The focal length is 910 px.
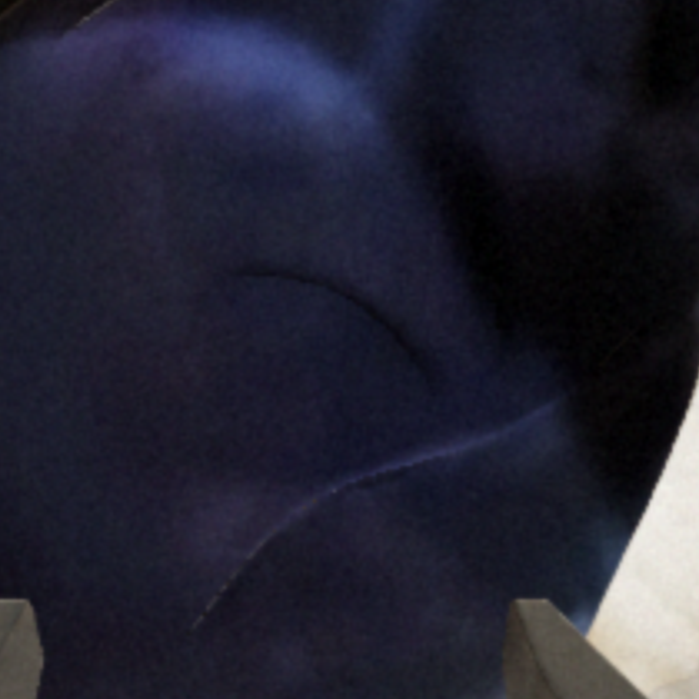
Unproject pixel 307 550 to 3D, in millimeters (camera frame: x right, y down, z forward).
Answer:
(-10, 48, 211)

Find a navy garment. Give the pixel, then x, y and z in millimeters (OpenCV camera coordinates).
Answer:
(168,221), at (-44, -30, 221)

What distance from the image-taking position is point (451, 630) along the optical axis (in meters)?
0.21

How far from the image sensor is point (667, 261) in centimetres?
23.0

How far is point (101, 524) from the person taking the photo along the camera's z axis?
0.694ft

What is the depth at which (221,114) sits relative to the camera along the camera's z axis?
22.7cm

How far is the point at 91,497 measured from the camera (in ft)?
0.70

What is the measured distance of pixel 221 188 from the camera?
0.22 metres

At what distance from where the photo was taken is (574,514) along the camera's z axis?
0.740 feet

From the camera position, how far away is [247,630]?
0.21 metres

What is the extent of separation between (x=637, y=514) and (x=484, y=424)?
2.11 inches

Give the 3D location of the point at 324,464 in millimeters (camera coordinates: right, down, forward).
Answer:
(-6, 27, 205)
